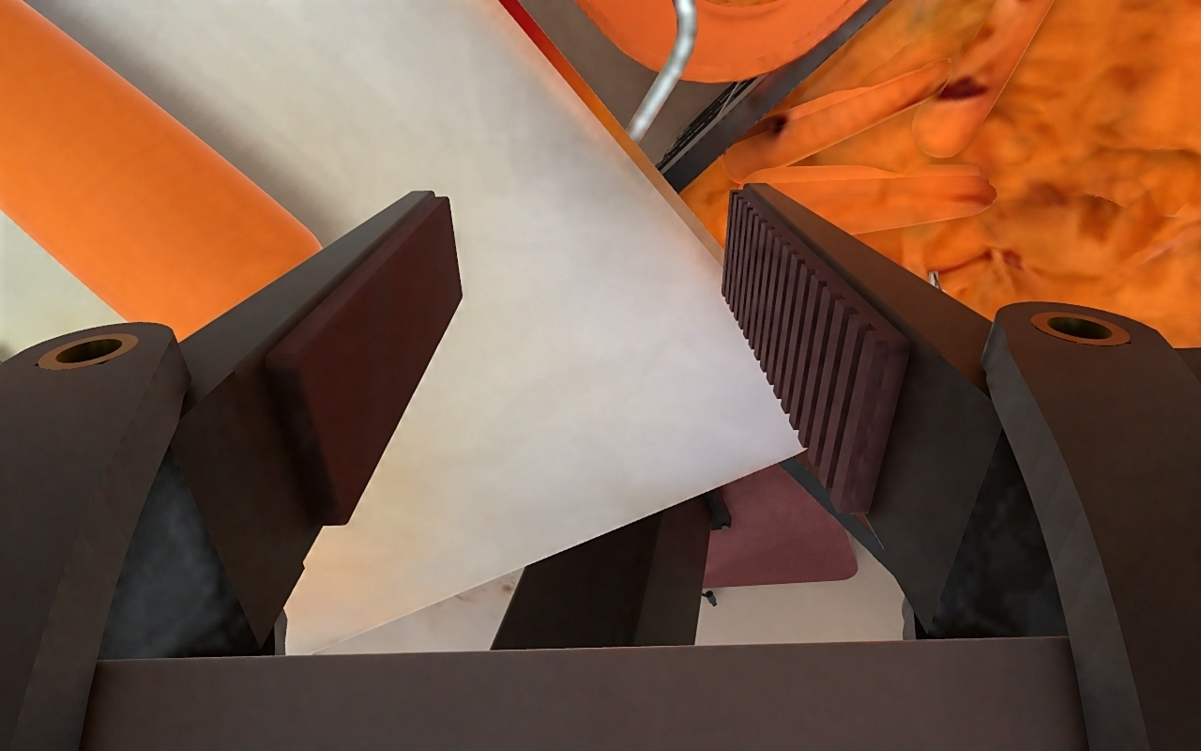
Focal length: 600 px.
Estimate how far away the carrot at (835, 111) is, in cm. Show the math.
Actual span ≈ 2.6 cm
Opposite edges: (829, 93), (846, 138)
Span in pixels = √((846 - 829)² + (138 - 93)²) = 48 px
Distance from the camera = focal length · actual span / span in pixels = 600 · 2.6 / 48 = 32.5 cm
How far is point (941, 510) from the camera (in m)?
0.052
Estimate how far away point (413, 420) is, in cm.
24.0
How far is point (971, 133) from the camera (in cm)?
32.3
